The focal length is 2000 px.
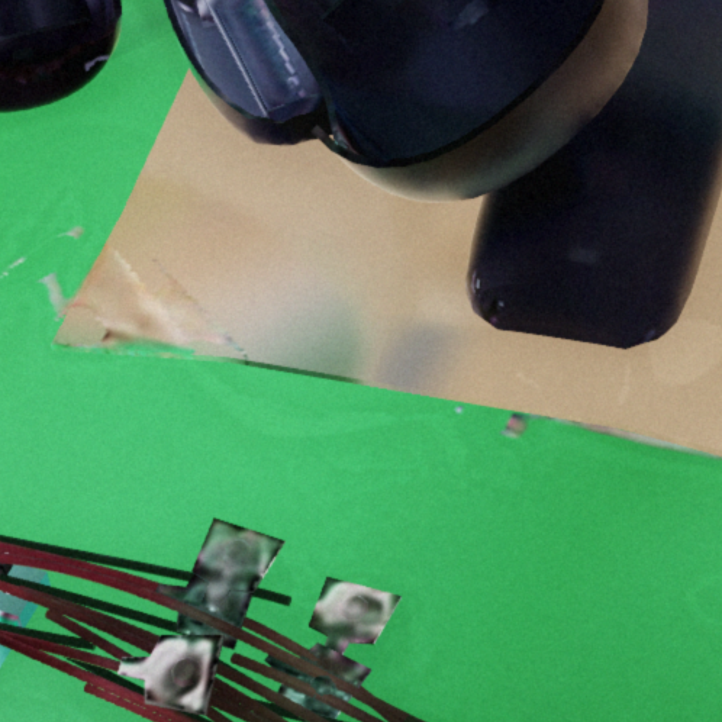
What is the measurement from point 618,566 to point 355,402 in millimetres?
64

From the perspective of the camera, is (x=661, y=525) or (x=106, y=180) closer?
(x=661, y=525)

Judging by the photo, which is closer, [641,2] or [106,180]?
[641,2]

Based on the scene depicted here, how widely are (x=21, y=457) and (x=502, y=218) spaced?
0.347 ft

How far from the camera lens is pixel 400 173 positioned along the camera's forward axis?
1.190ft

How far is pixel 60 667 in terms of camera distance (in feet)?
1.111

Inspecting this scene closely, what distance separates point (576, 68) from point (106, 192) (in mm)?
131

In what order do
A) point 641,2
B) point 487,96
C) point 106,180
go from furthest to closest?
point 106,180 → point 487,96 → point 641,2

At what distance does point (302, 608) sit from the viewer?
1.167ft

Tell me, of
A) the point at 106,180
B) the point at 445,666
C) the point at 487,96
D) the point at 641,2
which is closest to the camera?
the point at 445,666

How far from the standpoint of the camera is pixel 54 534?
1.223 ft

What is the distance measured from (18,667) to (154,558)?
0.032 metres

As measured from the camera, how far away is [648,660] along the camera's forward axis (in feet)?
1.122

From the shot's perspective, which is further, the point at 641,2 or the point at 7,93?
the point at 7,93

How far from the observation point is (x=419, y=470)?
1.237 feet

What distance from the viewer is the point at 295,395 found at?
0.394 m

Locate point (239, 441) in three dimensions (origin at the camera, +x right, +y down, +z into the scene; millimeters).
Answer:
(-23, 16, 386)

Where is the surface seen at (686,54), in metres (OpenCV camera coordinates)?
(0.067, -0.063, 0.413)

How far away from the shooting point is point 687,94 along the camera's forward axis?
1.340ft

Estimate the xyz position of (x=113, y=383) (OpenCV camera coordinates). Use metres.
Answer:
(-0.050, 0.005, 0.401)

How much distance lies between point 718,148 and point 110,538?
14.7 cm

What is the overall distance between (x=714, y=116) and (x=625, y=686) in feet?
0.426

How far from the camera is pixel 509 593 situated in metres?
0.354
